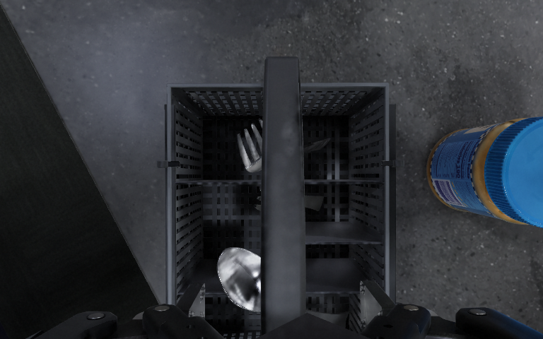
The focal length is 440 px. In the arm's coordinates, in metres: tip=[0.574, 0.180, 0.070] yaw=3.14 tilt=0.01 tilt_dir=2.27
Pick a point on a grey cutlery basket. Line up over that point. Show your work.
Grey cutlery basket: at (285, 222)
Where the gripper would land: (281, 298)
Gap right in the image ≈ 0.002 m
Gap up in the image ≈ 0.034 m
Image right, in the arm's axes = (cos(yaw), sin(yaw)) = (cos(3.14), sin(3.14)) = (-1.000, 0.002)
Image up, in the arm's axes = (-sin(yaw), cos(yaw)) = (-0.002, -1.000)
Move = gap right × image right + gap up × image up = 0.002 × (-1.000, 0.002) + 0.034 × (-0.002, -1.000) = (-0.002, -0.034) m
Goal = tip + move = (0.574, 0.180) + (-0.002, -0.034) = (0.572, 0.146) m
Length of the move = √((-0.002)² + (-0.034)²) = 0.034 m
Lined up before the move (within 0.02 m)? 0.034 ≥ 0.02, so no
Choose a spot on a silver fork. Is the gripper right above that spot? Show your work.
Silver fork: at (257, 163)
Where the gripper would land: (281, 298)
Gap right in the image ≈ -0.012 m
Gap up in the image ≈ 0.060 m
Image right, in the arm's axes = (cos(yaw), sin(yaw)) = (cos(3.14), sin(3.14)) = (-1.000, 0.002)
Image up, in the arm's axes = (-sin(yaw), cos(yaw)) = (-0.002, -1.000)
Move = gap right × image right + gap up × image up = -0.012 × (-1.000, 0.002) + 0.060 × (-0.002, -1.000) = (0.012, -0.060) m
Goal = tip + move = (0.574, 0.180) + (0.012, -0.060) = (0.586, 0.120) m
Length of the move = √(0.012² + (-0.060)²) = 0.061 m
Lined up (within 0.02 m)? 0.061 ≥ 0.02, so no
